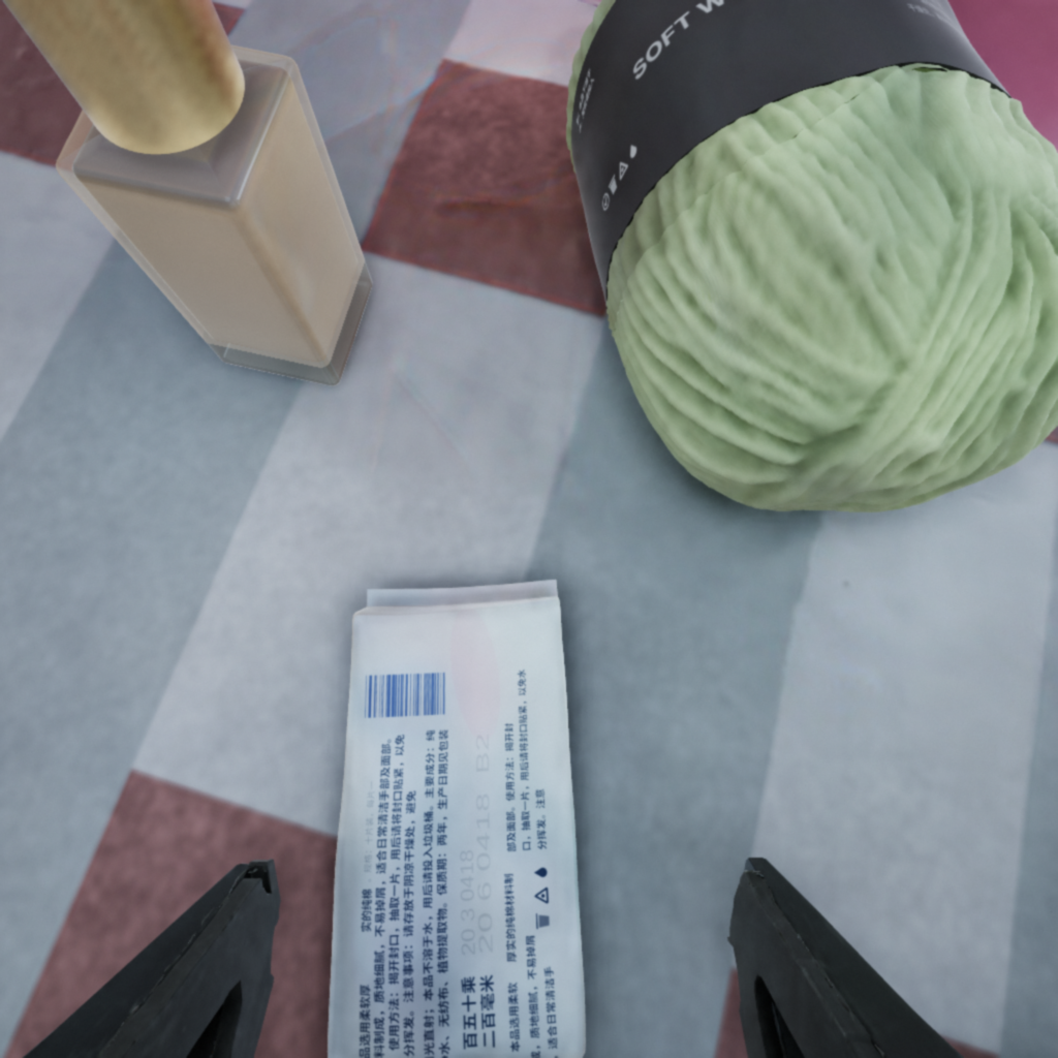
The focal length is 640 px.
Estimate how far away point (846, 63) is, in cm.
10.0
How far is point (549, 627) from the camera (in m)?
0.12
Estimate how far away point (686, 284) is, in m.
0.11
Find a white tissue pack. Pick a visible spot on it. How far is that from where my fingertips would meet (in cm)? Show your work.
Where the fingertips would meet: at (502, 894), depth ~ 9.5 cm
White tissue pack: at (473, 864), depth ~ 11.4 cm
Forward = object depth - fingertip depth = 11.4 - 9.5 = 1.9 cm
Right of the fingertips ~ -0.6 cm
Down from the fingertips ~ 0.6 cm
Distance = sqrt(forward**2 + right**2 + down**2) = sqrt(1.9**2 + (-0.6)**2 + 0.6**2) = 2.1 cm
